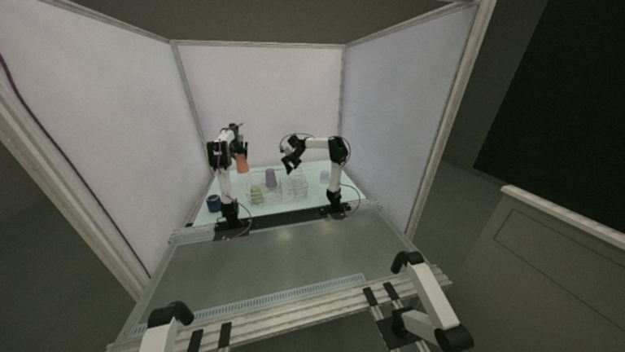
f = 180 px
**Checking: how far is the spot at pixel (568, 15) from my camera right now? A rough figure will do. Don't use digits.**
forty-seven centimetres

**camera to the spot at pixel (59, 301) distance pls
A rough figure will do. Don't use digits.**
one hundred forty-two centimetres

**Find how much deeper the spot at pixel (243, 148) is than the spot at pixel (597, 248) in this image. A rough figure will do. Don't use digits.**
eighty-one centimetres

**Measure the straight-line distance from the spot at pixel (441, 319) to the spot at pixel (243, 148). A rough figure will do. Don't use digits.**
one hundred twenty-five centimetres

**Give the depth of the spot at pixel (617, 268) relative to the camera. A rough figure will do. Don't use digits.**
forty-three centimetres

